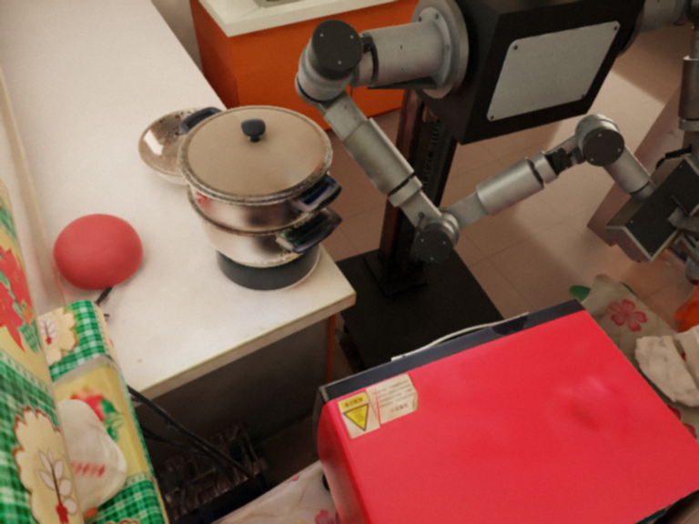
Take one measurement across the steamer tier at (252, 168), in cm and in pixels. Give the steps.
True size ≈ 27.9 cm
Endpoints: (179, 170), (329, 166)
Apparent size = sqrt((329 - 179)^2 + (170 - 166)^2) = 150 px
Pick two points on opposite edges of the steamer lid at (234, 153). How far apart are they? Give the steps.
True size ≈ 27.4 cm
Endpoints: (183, 153), (327, 153)
Apparent size = 327 - 183 = 144 px
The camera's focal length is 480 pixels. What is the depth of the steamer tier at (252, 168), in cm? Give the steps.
Depth = focal length * true size / apparent size = 480 * 27.9 / 150 = 89.3 cm
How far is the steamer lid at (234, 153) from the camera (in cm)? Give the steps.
Depth = focal length * true size / apparent size = 480 * 27.4 / 144 = 91.3 cm
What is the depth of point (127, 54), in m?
1.685
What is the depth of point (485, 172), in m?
2.546
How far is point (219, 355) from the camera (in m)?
1.008
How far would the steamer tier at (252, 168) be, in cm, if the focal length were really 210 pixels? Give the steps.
Depth = focal length * true size / apparent size = 210 * 27.9 / 150 = 39.1 cm
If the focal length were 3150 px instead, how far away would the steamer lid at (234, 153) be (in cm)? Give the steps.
Depth = focal length * true size / apparent size = 3150 * 27.4 / 144 = 599.4 cm
